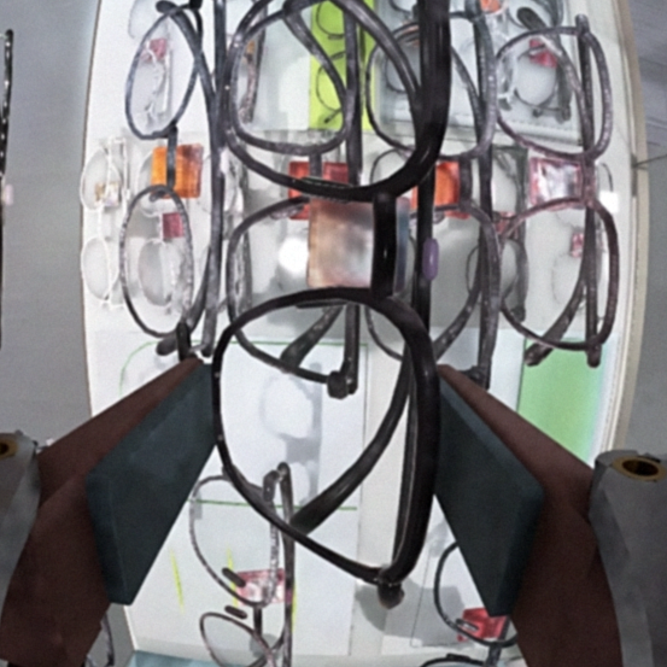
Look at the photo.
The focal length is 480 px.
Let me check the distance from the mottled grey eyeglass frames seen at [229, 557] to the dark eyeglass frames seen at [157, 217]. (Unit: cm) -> My estimate is 13.7 centimeters.
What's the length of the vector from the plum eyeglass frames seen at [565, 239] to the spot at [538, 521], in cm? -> Looks like 14.1 centimeters.
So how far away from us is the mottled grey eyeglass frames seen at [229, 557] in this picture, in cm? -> About 18.0 centimeters from the camera.
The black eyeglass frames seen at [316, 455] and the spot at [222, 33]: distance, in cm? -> Looks like 15.8 centimeters.
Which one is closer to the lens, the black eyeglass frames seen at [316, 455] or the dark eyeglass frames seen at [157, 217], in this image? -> The black eyeglass frames is closer.
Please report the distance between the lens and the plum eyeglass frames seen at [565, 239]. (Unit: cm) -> Maybe 16.3 centimeters.
